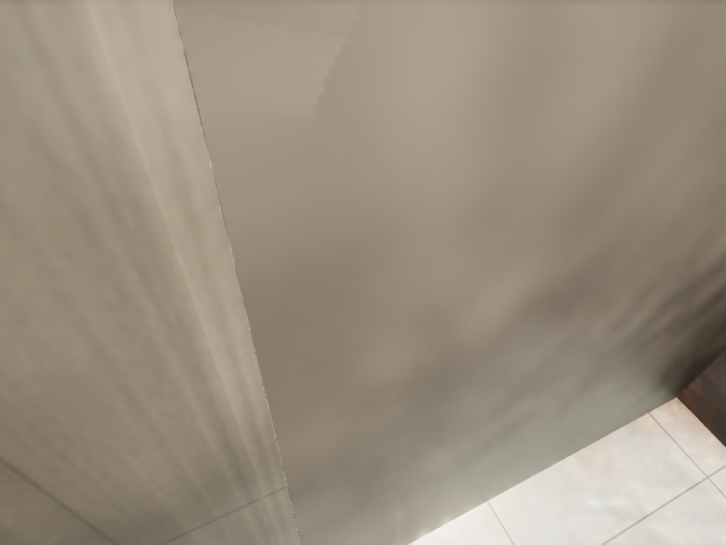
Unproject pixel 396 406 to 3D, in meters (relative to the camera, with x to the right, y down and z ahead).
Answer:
(0.038, 0.153, 0.558)

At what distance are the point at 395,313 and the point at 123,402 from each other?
21.4cm

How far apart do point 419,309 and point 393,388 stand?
0.131 metres

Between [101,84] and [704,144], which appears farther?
[704,144]

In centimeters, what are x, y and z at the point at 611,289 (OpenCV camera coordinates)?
(30.6, 2.1, 60.2)

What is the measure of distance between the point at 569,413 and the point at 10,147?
40.74 inches

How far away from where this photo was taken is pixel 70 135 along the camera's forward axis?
19.9 cm

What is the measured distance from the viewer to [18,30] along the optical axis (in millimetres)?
168

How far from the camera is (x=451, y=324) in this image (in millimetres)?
474

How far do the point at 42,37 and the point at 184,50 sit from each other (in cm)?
4.8

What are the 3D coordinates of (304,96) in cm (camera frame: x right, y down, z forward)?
(-2.8, -8.4, 23.4)

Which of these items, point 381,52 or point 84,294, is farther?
point 84,294

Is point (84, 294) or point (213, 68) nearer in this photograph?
point (213, 68)

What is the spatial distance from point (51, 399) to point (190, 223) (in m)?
0.152

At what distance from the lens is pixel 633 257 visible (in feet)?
1.845

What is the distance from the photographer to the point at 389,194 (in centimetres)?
30.7

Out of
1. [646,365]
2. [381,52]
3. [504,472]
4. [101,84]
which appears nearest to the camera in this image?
[101,84]

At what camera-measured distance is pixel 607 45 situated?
0.301 meters

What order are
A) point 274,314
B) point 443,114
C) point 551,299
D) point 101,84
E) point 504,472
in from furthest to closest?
point 504,472, point 551,299, point 274,314, point 443,114, point 101,84

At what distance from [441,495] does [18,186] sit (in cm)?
98.3

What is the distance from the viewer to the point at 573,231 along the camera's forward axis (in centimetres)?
45.2

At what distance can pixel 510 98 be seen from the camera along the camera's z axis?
0.971ft

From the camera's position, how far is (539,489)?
52.39 inches
